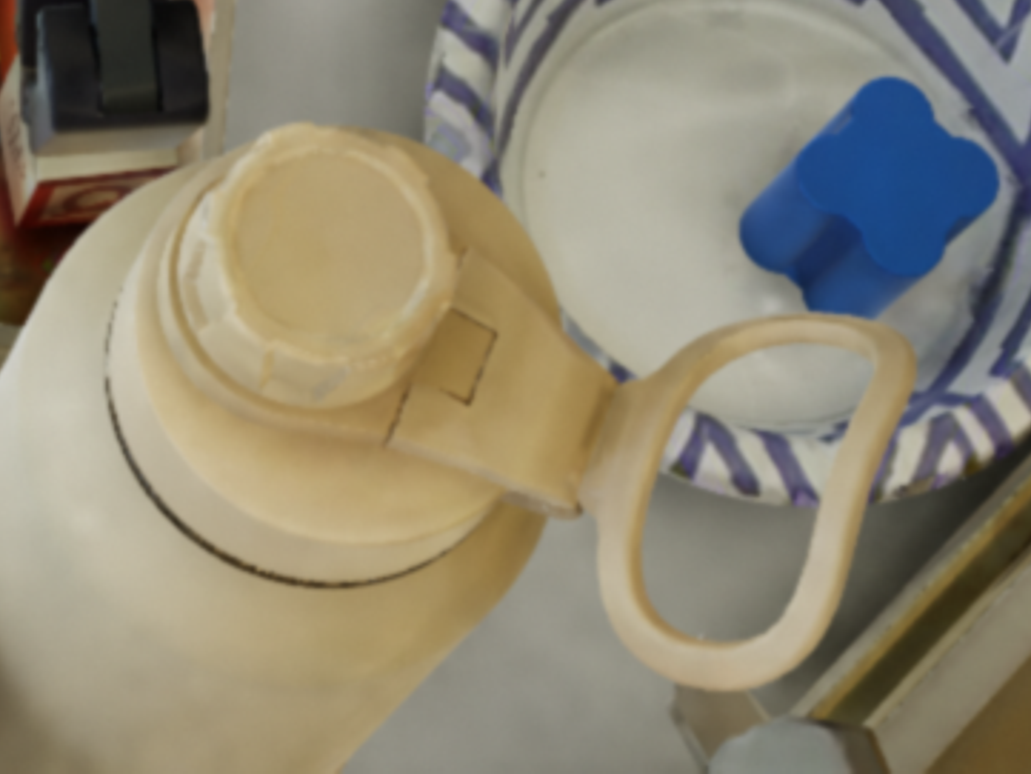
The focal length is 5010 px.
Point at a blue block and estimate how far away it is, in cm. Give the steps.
Location: (843, 204)
Edge pixels: (805, 145), (933, 268)
Size in the image = √((933 − 805)² + (268 − 145)²) = 178 px
True size ≈ 3.5 cm
Distance = focal length × true size ÷ size in the image = 5010 × 3.5 ÷ 178 = 98.5 cm
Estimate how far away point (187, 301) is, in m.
0.76
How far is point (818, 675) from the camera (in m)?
1.02
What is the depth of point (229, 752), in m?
0.84
